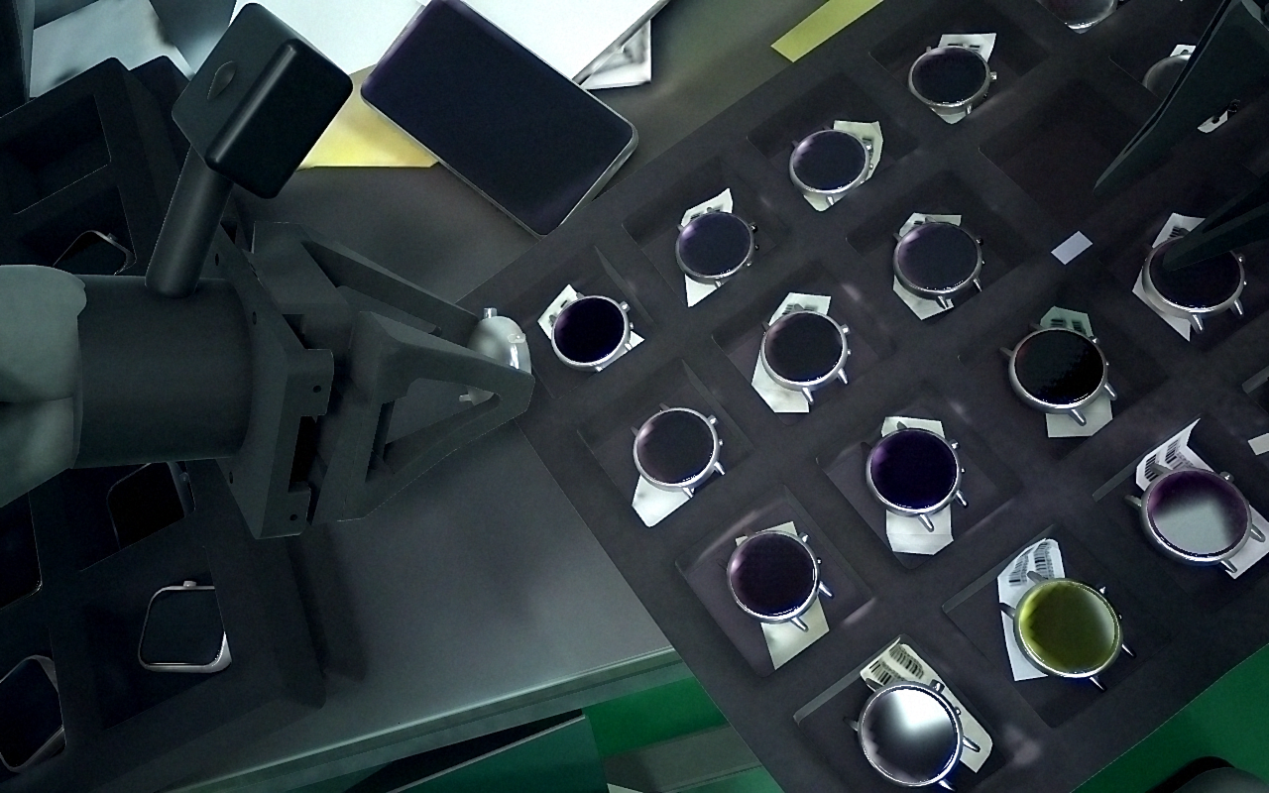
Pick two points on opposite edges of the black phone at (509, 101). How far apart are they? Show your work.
Physical size ≈ 8.1 cm
Endpoints: (454, 173), (543, 59)
Size in pixels = sqrt((543 - 454)^2 + (173 - 59)^2) = 145 px
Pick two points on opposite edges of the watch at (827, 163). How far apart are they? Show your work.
Physical size ≈ 4.0 cm
Endpoints: (810, 198), (844, 130)
Size in pixels = sqrt((844 - 810)^2 + (198 - 130)^2) = 76 px
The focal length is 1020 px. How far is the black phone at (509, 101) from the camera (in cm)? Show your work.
Depth = focal length * physical size / size in pixels = 1020 * 8.1 / 145 = 57.0 cm
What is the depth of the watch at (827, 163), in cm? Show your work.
Depth = focal length * physical size / size in pixels = 1020 * 4.0 / 76 = 53.7 cm
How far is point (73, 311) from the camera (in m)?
0.276
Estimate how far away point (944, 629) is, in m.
0.393
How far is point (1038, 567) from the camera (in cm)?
41.9
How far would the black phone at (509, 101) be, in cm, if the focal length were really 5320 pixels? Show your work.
Depth = focal length * physical size / size in pixels = 5320 * 8.1 / 145 = 297.2 cm
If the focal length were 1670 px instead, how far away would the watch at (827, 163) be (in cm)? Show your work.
Depth = focal length * physical size / size in pixels = 1670 * 4.0 / 76 = 87.9 cm
